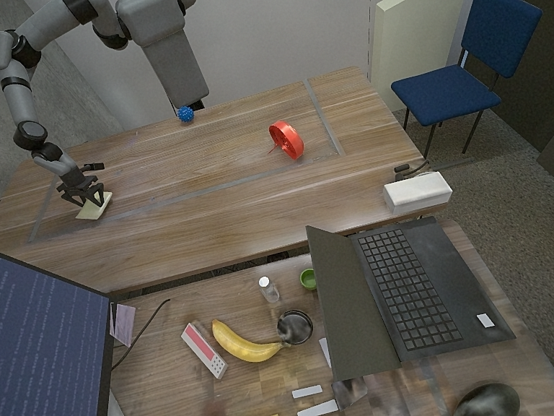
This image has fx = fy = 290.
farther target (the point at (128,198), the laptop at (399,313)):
point at (128,198)
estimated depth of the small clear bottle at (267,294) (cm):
64
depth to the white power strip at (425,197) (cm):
69
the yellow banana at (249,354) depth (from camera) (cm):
61
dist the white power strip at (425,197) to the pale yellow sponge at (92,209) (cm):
97
